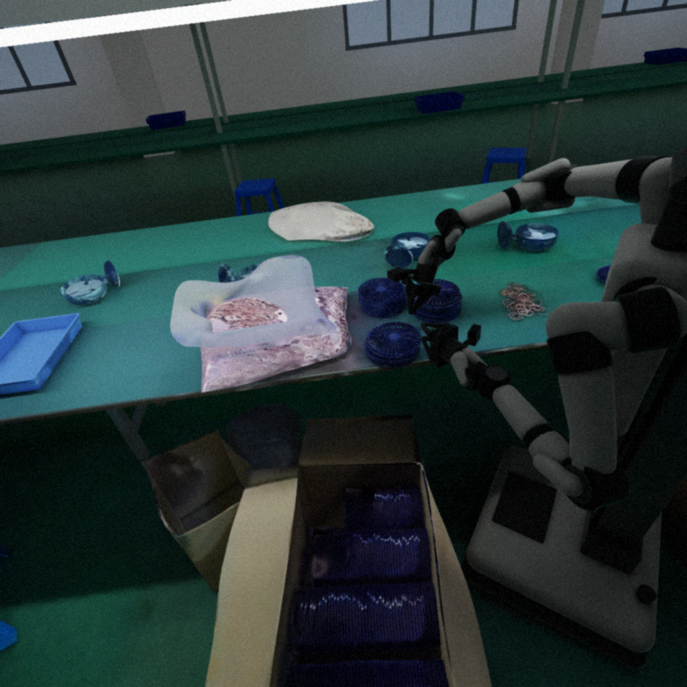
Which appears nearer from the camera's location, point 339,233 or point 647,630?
point 647,630

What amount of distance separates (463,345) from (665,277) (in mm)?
424

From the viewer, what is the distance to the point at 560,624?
45.65 inches

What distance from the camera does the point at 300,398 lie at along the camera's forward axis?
2.06m

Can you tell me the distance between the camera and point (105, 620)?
1360mm

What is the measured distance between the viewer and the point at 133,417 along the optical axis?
1842 mm

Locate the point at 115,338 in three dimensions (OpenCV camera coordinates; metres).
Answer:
(-0.730, -0.016, 1.351)

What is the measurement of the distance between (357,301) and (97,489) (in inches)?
53.36

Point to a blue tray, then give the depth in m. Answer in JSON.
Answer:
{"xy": [34, 351], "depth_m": 1.330}

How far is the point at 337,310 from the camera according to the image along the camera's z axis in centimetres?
126.6

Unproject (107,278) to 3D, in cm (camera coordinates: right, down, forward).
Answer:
(-88.7, -24.5, 158.7)

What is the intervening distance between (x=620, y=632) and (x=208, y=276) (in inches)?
65.43

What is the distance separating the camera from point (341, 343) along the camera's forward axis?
3.789ft

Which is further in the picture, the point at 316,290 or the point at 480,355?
the point at 316,290

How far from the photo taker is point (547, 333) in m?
0.72

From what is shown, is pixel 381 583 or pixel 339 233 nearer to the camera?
pixel 381 583

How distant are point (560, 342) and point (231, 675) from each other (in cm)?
94.4

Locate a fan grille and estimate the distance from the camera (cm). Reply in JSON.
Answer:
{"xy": [376, 289], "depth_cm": 132.7}

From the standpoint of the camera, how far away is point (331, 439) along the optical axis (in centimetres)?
137.0
